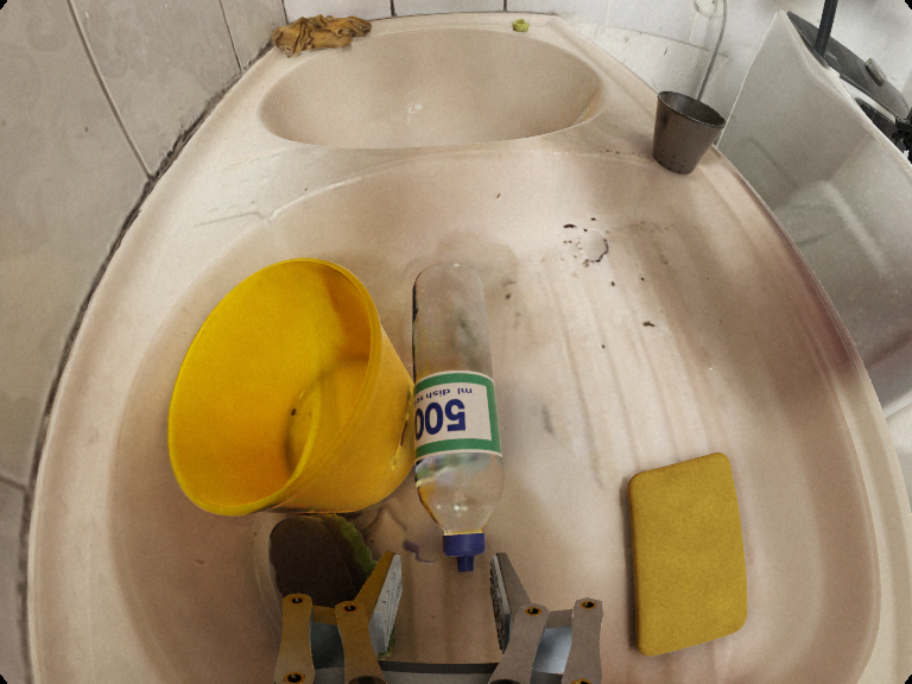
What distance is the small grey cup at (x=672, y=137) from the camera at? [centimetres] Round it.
25
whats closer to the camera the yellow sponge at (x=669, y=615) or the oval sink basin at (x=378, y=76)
yellow sponge
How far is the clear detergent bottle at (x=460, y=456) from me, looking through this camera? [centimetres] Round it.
20
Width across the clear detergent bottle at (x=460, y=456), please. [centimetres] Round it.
5
